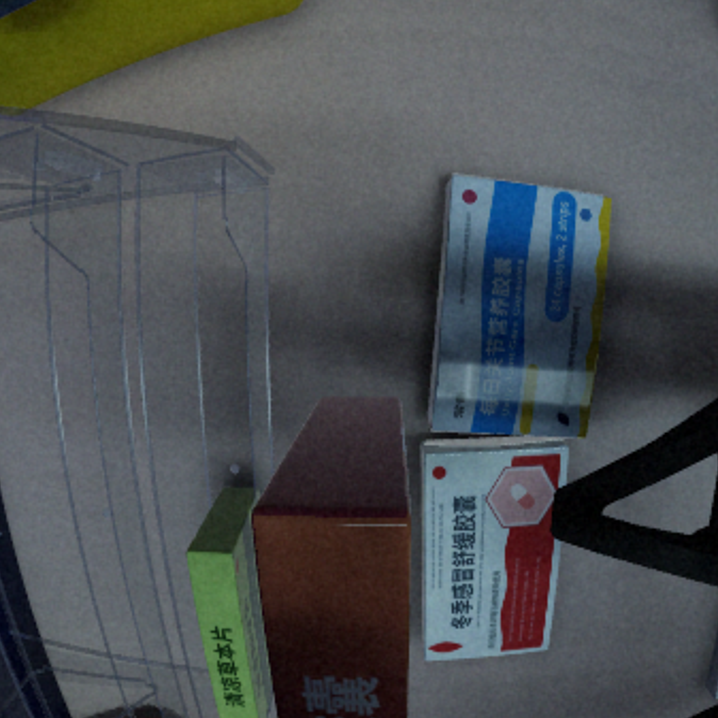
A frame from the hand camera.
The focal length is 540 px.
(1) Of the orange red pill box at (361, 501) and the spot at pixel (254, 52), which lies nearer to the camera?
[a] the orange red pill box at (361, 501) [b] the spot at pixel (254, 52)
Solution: a
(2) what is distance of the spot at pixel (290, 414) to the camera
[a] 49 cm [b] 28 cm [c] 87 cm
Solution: b
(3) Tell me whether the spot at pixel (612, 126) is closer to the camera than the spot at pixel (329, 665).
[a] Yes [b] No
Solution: b
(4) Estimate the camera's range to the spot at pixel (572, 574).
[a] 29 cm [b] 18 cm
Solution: a
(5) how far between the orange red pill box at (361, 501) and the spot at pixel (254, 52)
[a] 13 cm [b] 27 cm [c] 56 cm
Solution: b
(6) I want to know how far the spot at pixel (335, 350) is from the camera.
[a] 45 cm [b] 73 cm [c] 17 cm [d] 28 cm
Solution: d
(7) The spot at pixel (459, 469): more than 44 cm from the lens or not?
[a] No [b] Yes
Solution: a
